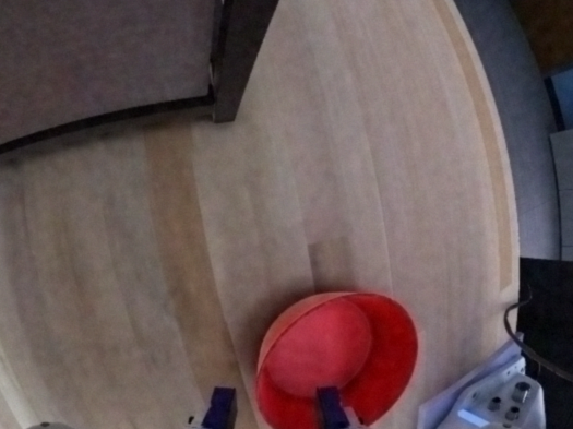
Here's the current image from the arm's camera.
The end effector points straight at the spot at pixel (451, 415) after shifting 19.9 cm right and 12.5 cm down.
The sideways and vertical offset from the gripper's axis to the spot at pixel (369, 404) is 7.2 cm right and 4.3 cm down.
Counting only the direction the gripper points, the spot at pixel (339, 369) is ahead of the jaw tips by 6.7 cm.
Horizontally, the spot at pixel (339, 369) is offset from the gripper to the right.
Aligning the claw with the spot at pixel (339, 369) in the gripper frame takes 5.2 cm right and 2.0 cm down.
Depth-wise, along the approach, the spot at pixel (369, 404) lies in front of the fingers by 4.2 cm.
